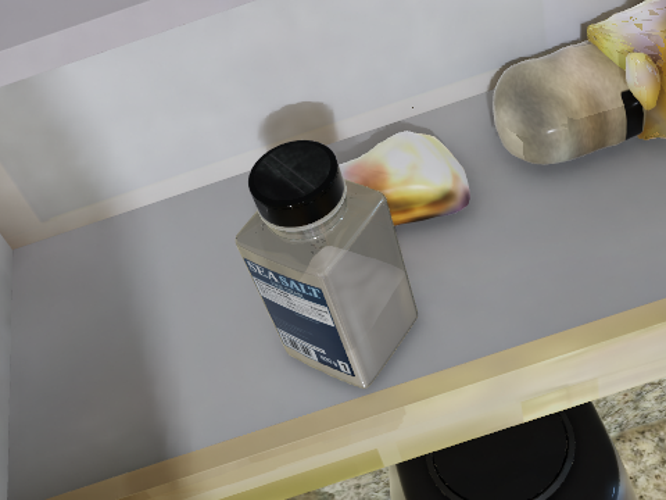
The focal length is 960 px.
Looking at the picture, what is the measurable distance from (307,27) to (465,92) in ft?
0.52

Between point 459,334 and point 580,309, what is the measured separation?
0.274ft

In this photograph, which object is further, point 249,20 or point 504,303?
point 249,20

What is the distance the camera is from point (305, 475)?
26.35 inches

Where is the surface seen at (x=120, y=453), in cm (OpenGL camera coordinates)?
(-14.8, -14.1, -66.5)

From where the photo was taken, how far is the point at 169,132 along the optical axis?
0.78m

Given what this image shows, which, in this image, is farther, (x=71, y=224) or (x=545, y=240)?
(x=71, y=224)

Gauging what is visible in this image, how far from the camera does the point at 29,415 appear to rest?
70.5 cm

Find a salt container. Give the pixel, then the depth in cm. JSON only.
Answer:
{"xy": [325, 317], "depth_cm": 59.4}

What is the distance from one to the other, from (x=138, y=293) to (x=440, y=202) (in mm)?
250

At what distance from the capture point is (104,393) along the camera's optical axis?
27.64 inches

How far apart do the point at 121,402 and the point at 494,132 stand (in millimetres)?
364

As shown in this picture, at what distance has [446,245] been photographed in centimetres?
71.8

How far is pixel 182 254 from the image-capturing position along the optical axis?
2.549ft

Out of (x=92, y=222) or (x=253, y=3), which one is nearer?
(x=253, y=3)

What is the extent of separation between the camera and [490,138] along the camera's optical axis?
30.76 inches

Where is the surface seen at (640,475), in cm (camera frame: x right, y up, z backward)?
(40.1, -29.4, -125.1)

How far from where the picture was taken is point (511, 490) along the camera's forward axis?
921mm
